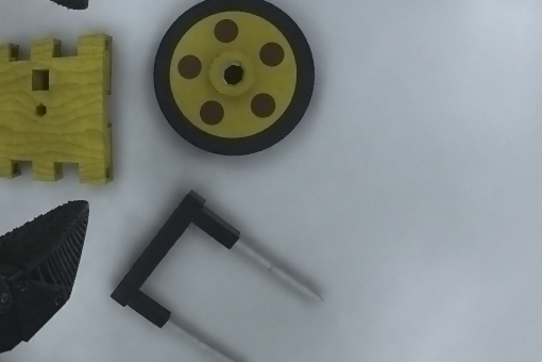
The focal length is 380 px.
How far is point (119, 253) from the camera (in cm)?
20.6
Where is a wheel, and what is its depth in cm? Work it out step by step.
Position in the image: (191, 77)
Endpoints: (153, 75), (314, 75)
Size in pixels = 314 - 153 = 161 px
Real size ~ 7.9 cm
Distance = focal length * real size / size in pixels = 380 * 7.9 / 161 = 18.6 cm
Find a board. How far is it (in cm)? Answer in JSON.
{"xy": [26, 121], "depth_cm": 18.8}
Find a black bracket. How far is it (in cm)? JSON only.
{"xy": [131, 285], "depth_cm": 19.6}
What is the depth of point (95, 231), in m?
0.205
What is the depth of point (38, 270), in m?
0.112
